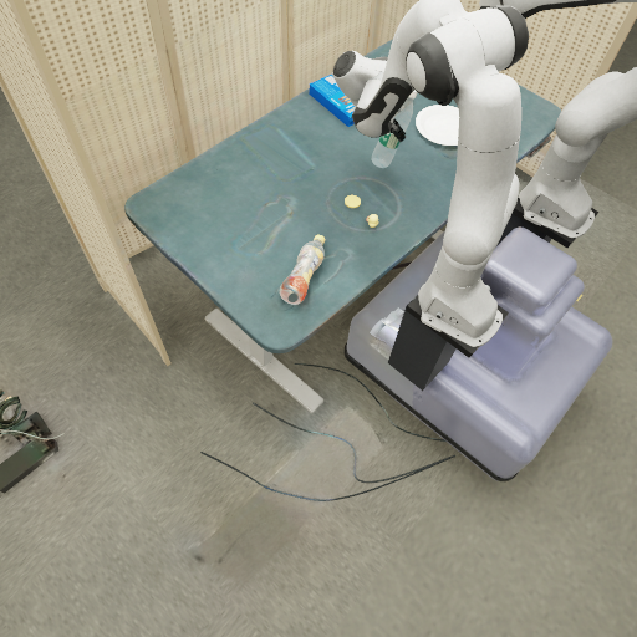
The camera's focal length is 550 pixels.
The clear water bottle at (x=387, y=148) appears at a camera distance of 160 cm.
Looking through the camera, the drink bottle at (x=306, y=266) is about 143 cm away.
The camera is separated from pixel (x=137, y=317) by 208 cm.
In this image, the depth of pixel (x=261, y=41) is roughly 200 cm.
From the look of it, pixel (x=93, y=152) is 184 cm from the camera.
